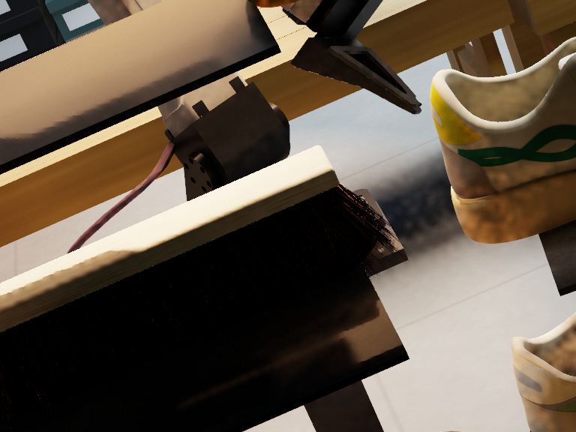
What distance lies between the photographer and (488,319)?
2304 millimetres

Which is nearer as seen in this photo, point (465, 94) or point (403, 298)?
point (465, 94)

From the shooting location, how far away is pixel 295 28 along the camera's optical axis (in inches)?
96.58

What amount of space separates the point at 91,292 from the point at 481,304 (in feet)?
5.403

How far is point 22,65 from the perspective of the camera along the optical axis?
756mm

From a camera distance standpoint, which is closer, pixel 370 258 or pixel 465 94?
pixel 465 94

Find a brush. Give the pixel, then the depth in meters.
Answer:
[306, 250], 0.762 meters

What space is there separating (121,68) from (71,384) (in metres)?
0.178

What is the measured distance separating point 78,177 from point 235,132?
1213 mm

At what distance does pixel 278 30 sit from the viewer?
247.8 cm

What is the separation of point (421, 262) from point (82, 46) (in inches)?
71.76

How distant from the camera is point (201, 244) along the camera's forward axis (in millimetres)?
753

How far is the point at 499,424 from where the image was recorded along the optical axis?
2067 millimetres

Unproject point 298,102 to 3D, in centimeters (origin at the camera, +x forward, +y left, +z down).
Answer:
(237.0, -1.7, -18.1)

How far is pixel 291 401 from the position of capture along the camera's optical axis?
2.312 feet

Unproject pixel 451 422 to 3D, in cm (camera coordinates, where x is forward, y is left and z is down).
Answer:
(211.2, -23.3, 29.4)

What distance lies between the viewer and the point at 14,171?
2374mm

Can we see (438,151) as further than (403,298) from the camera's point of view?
Yes
